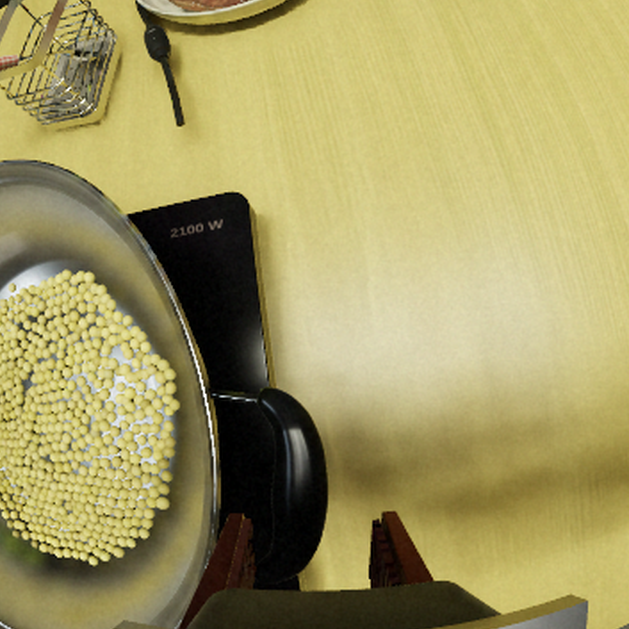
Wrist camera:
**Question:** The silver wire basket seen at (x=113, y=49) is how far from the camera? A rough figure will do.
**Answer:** I'd say 0.31 m.

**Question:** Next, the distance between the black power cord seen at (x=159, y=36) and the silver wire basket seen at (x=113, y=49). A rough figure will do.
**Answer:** My estimate is 0.07 m.

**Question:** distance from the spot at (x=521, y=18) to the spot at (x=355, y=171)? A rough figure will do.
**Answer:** Looks like 0.21 m.

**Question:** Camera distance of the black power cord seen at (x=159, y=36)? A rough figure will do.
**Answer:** Approximately 0.28 m.

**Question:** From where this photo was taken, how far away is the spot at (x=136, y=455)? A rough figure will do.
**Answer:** The camera is 0.23 m from the spot at (x=136, y=455).

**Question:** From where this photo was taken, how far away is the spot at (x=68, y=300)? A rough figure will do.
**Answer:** 0.25 m, roughly.

